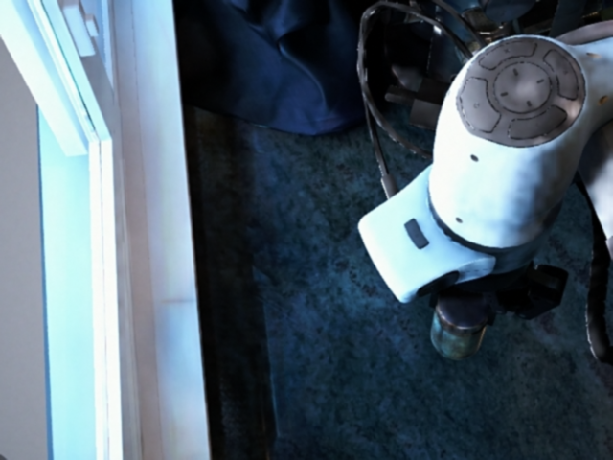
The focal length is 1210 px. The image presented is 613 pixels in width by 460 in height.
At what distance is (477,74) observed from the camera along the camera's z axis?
0.69 metres

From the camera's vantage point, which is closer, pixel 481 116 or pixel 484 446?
pixel 481 116

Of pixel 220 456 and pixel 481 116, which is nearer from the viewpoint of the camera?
pixel 481 116

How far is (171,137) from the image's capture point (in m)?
1.09

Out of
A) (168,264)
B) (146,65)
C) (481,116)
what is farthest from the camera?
(146,65)

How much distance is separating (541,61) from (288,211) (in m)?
0.50

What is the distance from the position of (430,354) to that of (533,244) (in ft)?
1.04

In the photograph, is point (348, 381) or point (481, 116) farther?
point (348, 381)

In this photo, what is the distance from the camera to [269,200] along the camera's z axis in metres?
1.15

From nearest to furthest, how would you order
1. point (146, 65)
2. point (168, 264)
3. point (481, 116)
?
point (481, 116) → point (168, 264) → point (146, 65)

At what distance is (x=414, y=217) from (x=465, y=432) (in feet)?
1.06

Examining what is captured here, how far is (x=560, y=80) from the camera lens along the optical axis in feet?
2.20

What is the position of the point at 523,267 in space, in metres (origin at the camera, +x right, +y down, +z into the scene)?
(0.153, 0.027, 0.851)

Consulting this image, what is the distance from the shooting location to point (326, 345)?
109.4cm

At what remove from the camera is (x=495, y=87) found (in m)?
0.68

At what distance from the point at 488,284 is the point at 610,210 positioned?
0.15 metres

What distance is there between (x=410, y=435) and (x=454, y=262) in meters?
0.32

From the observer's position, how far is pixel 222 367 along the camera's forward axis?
109.0 centimetres

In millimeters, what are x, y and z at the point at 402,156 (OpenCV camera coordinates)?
(92, -70, 1161)

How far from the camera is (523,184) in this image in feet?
2.28

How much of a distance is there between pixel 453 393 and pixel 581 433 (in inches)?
4.56

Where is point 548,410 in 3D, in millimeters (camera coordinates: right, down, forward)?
(212, 159, 1064)

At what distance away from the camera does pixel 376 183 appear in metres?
1.15
